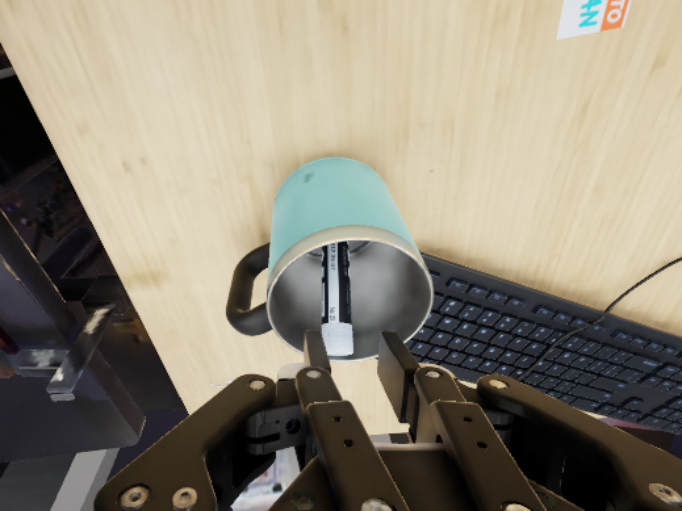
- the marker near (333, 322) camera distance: 22 cm
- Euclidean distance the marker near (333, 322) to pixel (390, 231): 6 cm
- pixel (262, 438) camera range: 11 cm
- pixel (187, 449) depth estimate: 8 cm
